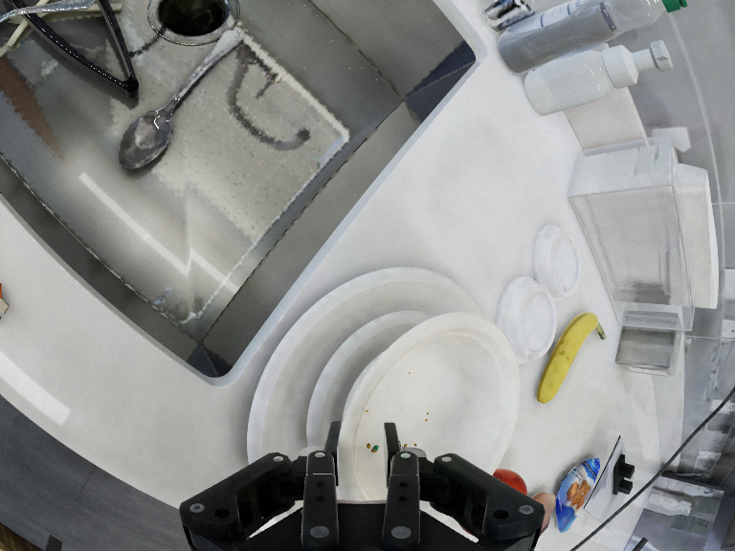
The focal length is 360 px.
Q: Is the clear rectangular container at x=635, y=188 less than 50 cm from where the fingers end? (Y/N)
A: Y
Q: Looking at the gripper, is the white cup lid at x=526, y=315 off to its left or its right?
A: right
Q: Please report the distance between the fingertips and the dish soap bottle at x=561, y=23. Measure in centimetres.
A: 40.2 cm
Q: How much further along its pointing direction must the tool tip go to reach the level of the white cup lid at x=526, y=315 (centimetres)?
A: 13.1 cm
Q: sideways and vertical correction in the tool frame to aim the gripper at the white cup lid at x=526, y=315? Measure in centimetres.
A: 15.6 cm right, then 5.1 cm up
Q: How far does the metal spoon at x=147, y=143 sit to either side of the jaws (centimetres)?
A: 22.1 cm left
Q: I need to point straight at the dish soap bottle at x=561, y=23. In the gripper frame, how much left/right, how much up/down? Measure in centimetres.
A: 19.6 cm right, then 34.3 cm up
